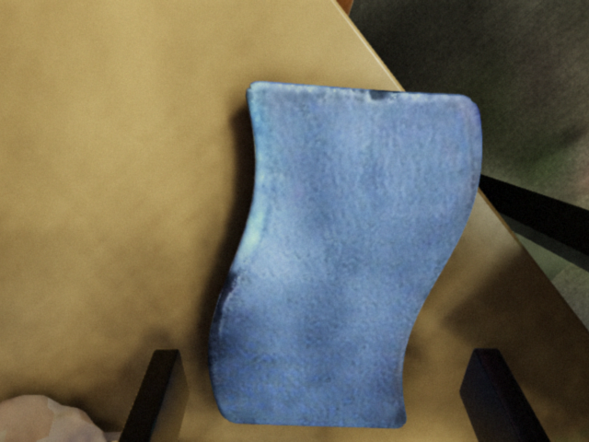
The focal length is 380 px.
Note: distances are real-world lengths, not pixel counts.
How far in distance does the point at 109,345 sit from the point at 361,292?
0.311 ft

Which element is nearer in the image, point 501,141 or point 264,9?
point 264,9

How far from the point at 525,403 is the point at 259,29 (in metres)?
0.123

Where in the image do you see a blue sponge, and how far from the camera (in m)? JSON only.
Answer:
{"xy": [298, 333], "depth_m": 0.116}

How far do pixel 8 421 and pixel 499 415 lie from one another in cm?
15.2

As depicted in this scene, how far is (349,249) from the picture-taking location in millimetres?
109

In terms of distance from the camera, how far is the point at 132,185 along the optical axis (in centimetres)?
12.5

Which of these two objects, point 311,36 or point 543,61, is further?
point 543,61

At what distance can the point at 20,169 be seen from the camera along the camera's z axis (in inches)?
4.88

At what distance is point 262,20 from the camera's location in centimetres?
11.2

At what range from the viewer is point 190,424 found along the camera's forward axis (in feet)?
0.496

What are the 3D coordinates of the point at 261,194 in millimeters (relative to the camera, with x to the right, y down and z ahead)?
(-9, -7, 105)

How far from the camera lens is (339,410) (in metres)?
0.124

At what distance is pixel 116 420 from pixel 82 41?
13.5 centimetres

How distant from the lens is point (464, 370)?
14.5 centimetres

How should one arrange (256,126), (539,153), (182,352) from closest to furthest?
(256,126) → (182,352) → (539,153)

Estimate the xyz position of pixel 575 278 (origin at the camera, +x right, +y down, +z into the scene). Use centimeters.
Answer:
(69.6, 14.2, 94.5)

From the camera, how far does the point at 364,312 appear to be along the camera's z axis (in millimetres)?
115
